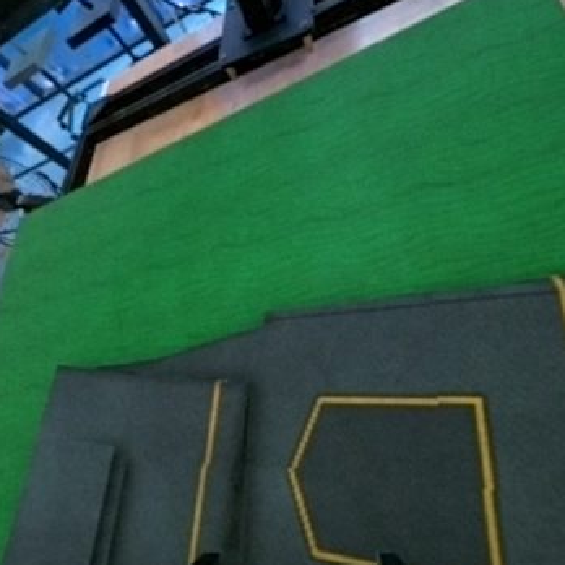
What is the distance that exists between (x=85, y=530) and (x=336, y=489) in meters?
0.127

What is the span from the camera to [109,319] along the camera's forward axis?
8.76 inches

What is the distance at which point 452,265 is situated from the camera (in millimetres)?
129

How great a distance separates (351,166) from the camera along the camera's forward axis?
0.600 ft

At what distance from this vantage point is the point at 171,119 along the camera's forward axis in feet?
1.683

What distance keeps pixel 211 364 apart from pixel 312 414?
0.214 ft

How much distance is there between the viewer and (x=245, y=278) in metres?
0.181

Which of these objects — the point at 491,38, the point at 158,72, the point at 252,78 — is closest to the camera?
the point at 491,38

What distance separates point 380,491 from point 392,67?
24.6 centimetres

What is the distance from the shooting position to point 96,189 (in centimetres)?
31.2

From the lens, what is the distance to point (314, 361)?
128mm

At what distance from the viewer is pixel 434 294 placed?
0.120 metres

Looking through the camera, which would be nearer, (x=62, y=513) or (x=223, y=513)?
(x=223, y=513)

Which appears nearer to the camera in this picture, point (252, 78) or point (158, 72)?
point (252, 78)

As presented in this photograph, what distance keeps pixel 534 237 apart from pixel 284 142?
166 millimetres

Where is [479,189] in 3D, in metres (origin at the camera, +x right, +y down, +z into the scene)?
(0.100, -0.043, 0.140)

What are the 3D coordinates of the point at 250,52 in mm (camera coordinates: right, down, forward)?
(-34, -287, 434)

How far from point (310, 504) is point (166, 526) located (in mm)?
70

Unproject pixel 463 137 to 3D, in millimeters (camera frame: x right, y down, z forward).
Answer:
(99, -73, 158)

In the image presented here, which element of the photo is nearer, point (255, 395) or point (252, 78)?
point (255, 395)

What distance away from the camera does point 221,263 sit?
196 millimetres

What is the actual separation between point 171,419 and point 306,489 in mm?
78

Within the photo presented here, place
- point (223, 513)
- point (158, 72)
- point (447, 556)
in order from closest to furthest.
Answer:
point (447, 556)
point (223, 513)
point (158, 72)
